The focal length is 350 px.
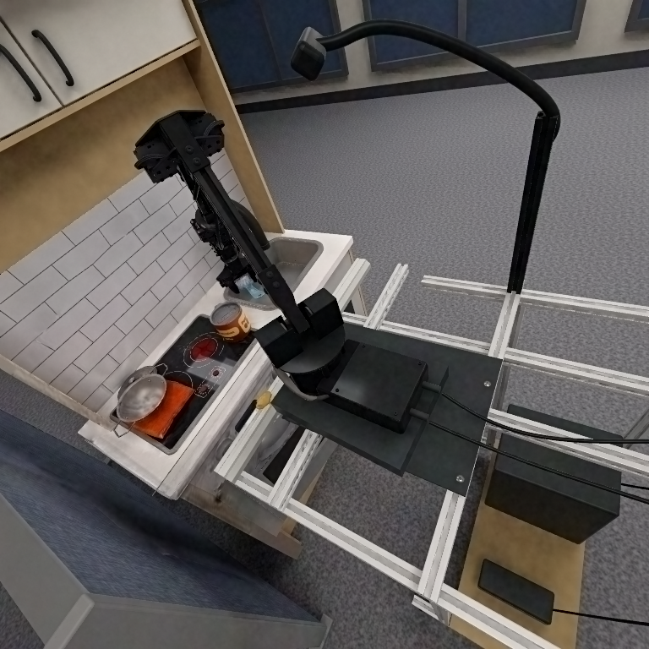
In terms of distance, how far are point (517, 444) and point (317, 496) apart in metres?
0.637

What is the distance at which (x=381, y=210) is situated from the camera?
2.063 meters

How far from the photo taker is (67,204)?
58.1 cm

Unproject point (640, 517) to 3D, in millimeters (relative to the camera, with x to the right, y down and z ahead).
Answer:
(787, 480, 871)

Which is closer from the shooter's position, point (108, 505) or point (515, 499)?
point (108, 505)

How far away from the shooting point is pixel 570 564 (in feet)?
2.570

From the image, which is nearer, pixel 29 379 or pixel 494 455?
pixel 29 379

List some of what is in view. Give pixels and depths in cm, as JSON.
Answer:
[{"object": "metal pan", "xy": [136, 400], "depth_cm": 66.3}, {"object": "can", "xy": [237, 329], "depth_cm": 69.9}]

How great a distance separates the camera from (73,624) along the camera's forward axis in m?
0.292

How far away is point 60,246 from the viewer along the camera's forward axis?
0.585m

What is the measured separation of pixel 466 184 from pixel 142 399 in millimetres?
2014

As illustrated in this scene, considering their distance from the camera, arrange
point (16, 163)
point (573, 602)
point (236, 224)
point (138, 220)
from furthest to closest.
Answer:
point (573, 602) → point (138, 220) → point (16, 163) → point (236, 224)

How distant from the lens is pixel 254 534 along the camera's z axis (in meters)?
0.783

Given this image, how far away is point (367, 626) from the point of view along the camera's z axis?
87.1 centimetres

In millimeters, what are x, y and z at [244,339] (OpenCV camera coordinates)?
(-163, 30, 717)

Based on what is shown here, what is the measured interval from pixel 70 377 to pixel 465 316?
1292 millimetres

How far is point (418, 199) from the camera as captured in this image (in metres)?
2.038

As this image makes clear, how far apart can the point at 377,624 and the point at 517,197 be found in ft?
6.252
